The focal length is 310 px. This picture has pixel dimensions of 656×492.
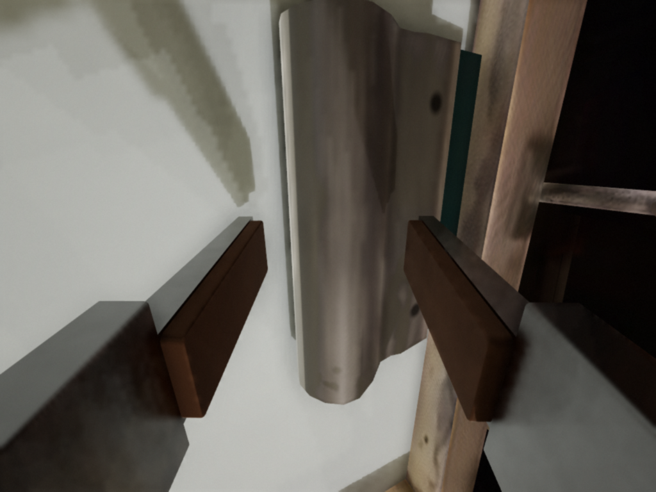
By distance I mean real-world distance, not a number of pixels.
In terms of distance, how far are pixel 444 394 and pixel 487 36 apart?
0.16 m

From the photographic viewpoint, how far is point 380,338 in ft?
0.37

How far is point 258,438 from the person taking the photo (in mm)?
130

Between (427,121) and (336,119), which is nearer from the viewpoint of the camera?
(336,119)

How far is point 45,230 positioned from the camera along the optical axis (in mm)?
77

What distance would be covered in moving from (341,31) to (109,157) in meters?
0.07

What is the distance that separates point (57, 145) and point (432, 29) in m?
0.12

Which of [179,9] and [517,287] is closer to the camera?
[179,9]

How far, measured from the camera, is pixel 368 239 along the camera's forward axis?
0.285ft

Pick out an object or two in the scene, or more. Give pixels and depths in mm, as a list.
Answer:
- grey metal squeegee (349,120): 73 mm

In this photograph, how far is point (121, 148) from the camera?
7.9 centimetres

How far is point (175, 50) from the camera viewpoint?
3.09 inches

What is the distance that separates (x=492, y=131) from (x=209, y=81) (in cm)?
9.7

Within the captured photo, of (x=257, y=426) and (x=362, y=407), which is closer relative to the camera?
(x=257, y=426)

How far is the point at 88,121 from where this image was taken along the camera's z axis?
0.07 m

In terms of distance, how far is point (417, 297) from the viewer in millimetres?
71

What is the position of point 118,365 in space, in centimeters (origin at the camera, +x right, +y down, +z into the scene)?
(-2.1, 1.2, 3.1)

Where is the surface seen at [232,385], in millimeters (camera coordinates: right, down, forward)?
(-36, 53, 116)
